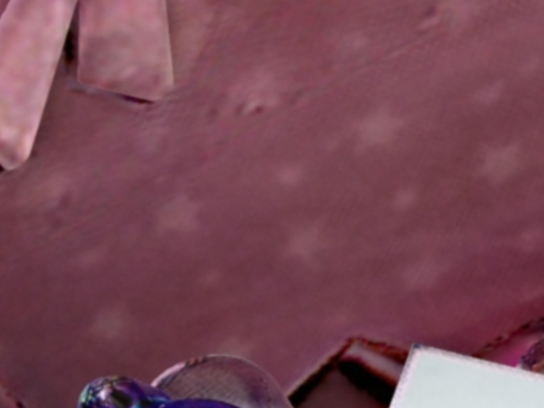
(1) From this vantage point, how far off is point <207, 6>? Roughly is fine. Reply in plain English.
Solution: The estimated depth of point <207, 6> from the camera is 40 cm.
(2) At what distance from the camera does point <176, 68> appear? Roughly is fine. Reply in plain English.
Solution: Point <176, 68> is at a depth of 41 cm.
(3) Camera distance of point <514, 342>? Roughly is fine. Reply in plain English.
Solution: Relative to the camera, point <514, 342> sits at a depth of 47 cm.
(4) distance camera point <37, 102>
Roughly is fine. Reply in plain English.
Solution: In this image, the depth of point <37, 102> is roughly 40 cm.
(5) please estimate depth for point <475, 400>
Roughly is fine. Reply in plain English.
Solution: Measured from the camera, point <475, 400> is 43 cm away.
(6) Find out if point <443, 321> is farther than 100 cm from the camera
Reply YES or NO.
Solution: NO
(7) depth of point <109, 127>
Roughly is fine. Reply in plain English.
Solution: The camera sees point <109, 127> at a depth of 42 cm.
